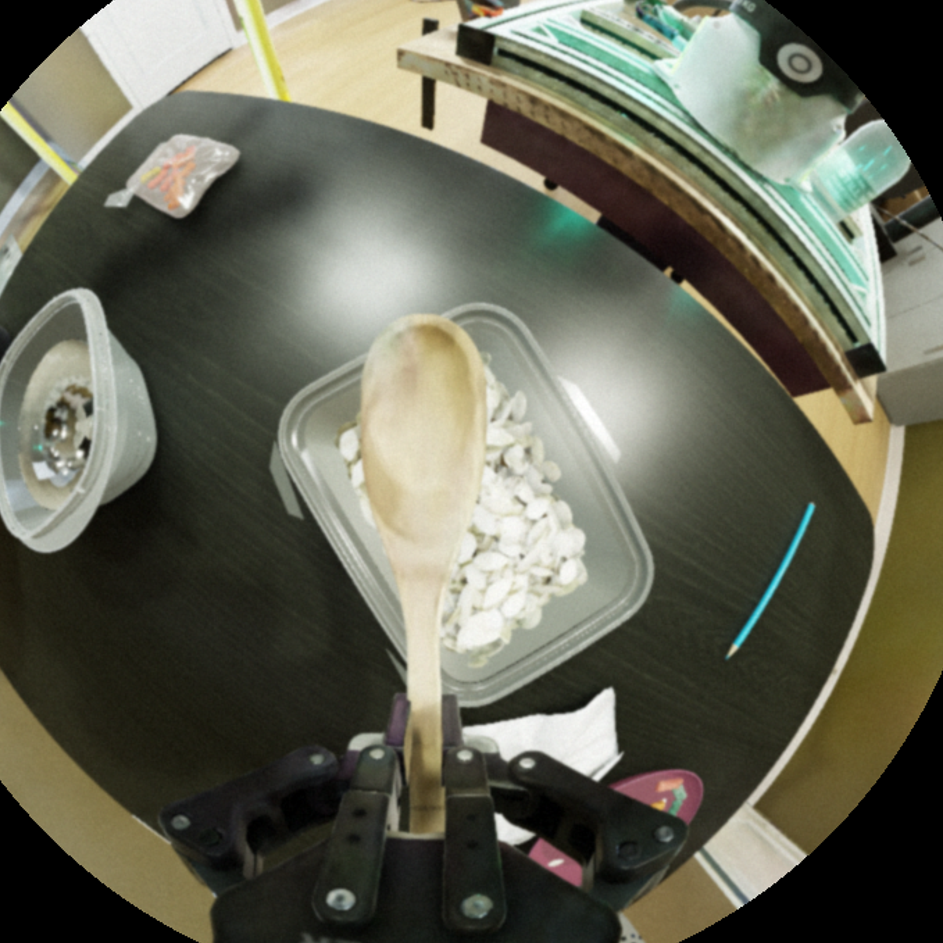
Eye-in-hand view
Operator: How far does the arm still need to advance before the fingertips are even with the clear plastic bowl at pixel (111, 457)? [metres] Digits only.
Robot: 0.014
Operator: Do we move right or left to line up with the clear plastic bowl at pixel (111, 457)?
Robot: left
